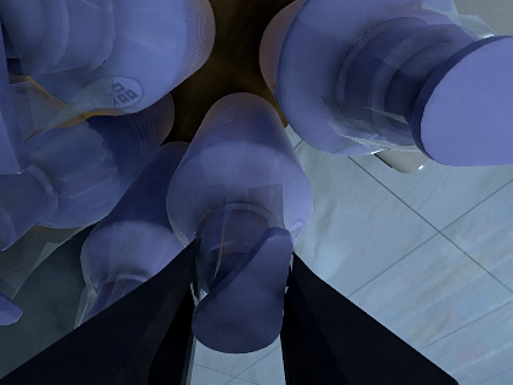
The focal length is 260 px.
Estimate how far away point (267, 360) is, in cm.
171.7
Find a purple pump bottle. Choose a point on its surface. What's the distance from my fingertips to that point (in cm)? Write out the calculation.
Where the fingertips would meet: at (238, 249), depth ≈ 11.7 cm
Purple pump bottle: at (254, 230), depth ≈ 8.2 cm
Forward = object depth − fingertip depth = 8.2 − 11.7 = -3.5 cm
Right of the fingertips ≈ 0.6 cm
Down from the fingertips ≈ -1.3 cm
Distance = √(forward² + right² + down²) = √((-3.5)² + 0.6² + (-1.3)²) = 3.8 cm
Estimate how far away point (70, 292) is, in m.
0.180
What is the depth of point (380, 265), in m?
1.284
